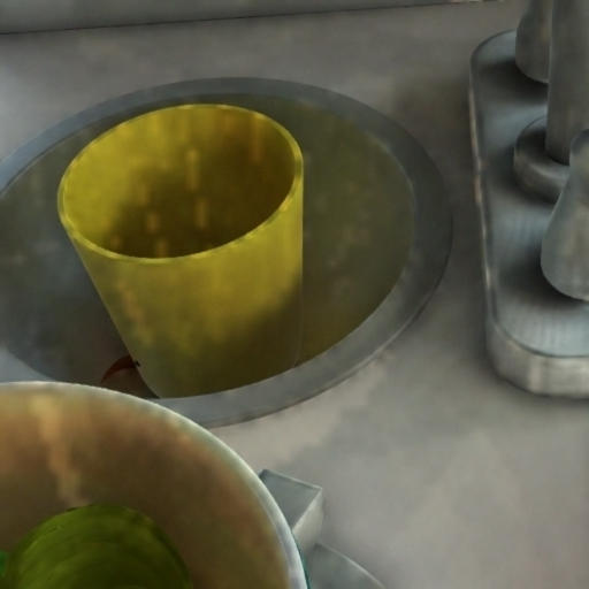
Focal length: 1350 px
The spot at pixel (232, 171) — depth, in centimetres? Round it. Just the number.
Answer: 46
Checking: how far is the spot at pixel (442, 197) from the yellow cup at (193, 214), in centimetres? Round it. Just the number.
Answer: 9
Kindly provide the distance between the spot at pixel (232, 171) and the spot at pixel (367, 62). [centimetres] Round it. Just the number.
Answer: 7
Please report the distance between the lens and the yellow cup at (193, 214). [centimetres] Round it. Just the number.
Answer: 47
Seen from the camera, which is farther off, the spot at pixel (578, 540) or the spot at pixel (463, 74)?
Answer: spot at pixel (463, 74)
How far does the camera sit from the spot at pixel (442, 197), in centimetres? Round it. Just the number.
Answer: 43
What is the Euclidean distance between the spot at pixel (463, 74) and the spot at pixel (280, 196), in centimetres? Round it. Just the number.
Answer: 9
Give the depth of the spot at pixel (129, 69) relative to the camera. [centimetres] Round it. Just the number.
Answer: 50
